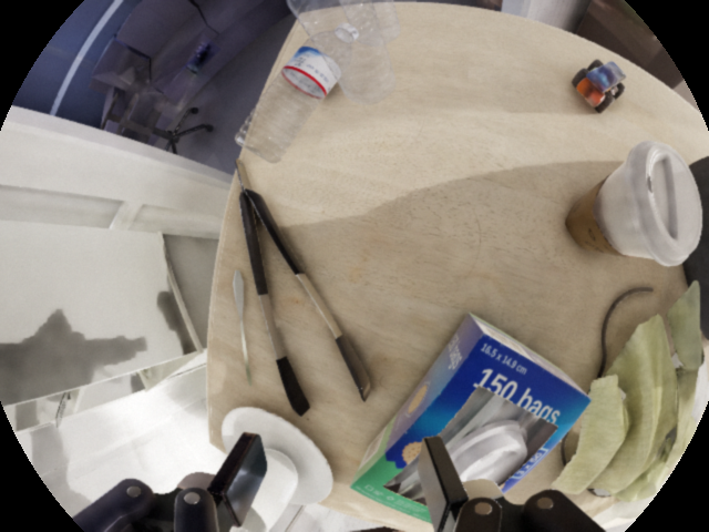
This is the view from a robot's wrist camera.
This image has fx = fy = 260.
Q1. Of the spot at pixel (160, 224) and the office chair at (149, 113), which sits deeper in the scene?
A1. office chair at (149, 113)

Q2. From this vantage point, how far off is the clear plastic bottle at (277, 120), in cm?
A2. 23.5

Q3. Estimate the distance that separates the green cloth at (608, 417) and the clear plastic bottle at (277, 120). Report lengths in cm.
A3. 46.0

